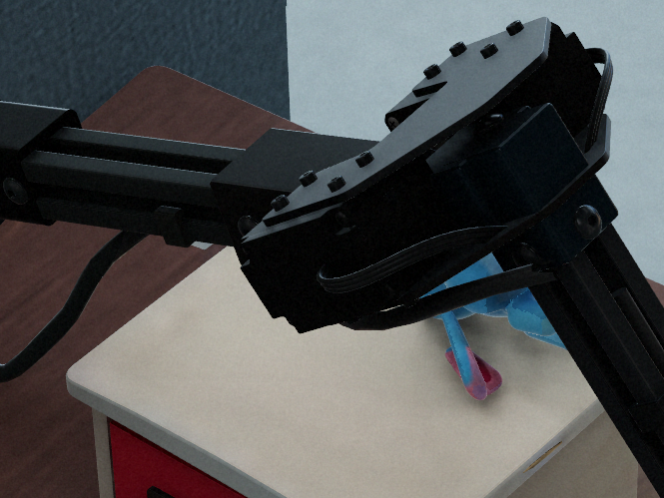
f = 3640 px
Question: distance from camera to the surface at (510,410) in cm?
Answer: 121.7 cm

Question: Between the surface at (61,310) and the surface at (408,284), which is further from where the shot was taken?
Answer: The surface at (61,310)

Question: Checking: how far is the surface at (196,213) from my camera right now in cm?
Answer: 101.6 cm

